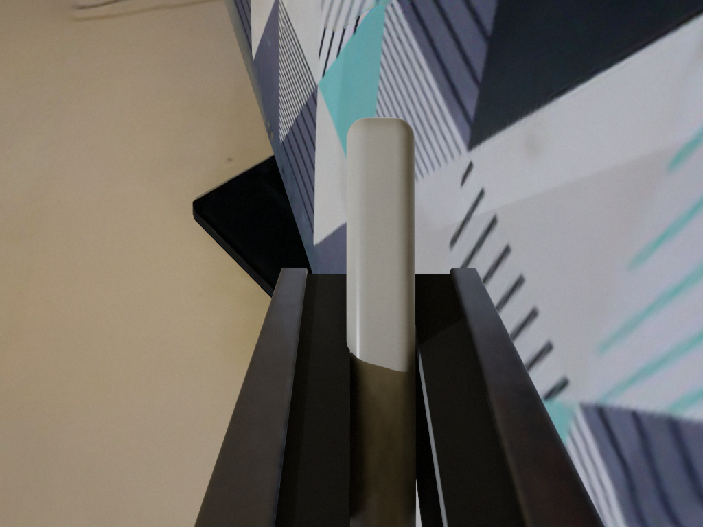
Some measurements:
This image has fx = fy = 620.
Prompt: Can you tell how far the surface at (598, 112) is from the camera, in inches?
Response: 10.4 inches

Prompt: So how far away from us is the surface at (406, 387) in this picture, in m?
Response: 0.087 metres

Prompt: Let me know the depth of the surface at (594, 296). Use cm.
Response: 28.2 centimetres

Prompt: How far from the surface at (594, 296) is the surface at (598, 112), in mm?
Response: 82 millimetres

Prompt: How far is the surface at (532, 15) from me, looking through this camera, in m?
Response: 0.295 metres

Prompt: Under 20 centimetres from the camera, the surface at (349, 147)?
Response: yes

